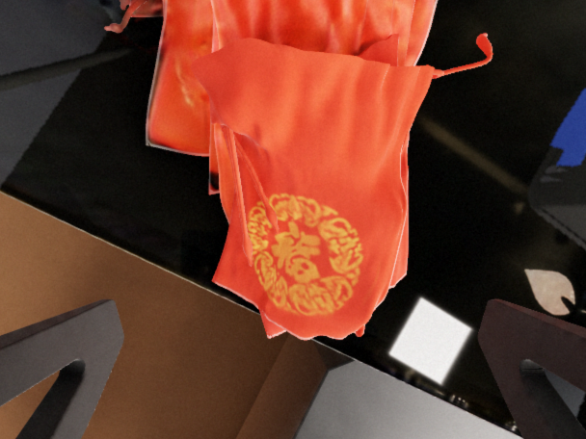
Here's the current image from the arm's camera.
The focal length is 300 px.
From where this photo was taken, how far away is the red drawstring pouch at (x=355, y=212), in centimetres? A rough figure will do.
13 centimetres.
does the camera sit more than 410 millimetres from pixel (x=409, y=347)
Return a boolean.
False
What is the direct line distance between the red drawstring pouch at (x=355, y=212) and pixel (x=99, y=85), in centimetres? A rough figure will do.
15 centimetres.
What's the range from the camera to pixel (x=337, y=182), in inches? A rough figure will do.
5 inches.
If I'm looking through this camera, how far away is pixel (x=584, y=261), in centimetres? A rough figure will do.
21 centimetres.
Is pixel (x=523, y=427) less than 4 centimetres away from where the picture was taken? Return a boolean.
False
